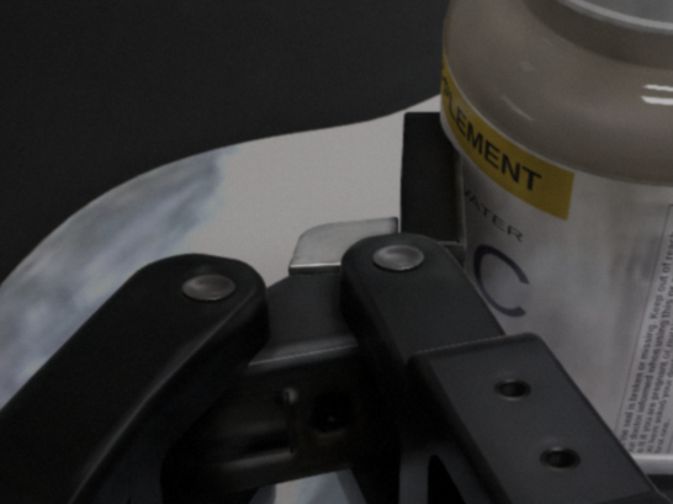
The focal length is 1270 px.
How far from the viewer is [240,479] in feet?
0.41

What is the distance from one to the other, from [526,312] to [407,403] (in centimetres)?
5.5

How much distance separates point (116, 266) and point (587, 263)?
127 millimetres

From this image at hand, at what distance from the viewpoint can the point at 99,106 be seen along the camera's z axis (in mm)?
316

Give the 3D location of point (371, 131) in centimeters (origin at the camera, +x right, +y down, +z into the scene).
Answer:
(0.8, -2.6, 27.5)

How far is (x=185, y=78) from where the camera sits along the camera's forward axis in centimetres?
32.2

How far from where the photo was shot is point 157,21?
1.112 feet

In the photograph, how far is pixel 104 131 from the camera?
12.19 inches

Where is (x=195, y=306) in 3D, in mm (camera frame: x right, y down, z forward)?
(-13, 5, 117)

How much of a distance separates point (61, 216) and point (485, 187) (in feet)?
0.53

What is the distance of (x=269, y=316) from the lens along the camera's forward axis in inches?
5.00

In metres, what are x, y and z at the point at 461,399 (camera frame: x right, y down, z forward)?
(0.010, 0.011, 0.097)

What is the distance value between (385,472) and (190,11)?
234 millimetres

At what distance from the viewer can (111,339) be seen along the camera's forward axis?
0.368 ft

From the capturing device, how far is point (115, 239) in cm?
25.6

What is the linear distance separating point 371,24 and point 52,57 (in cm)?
8.2

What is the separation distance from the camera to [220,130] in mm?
308
